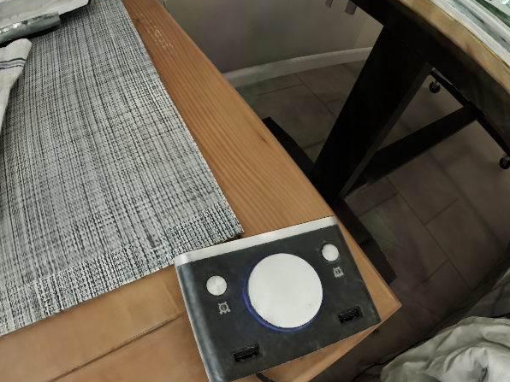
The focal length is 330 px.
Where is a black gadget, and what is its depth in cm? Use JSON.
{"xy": [275, 323], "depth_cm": 15.5}
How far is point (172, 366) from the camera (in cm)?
19.1
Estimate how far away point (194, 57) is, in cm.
34.1
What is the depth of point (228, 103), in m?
0.315
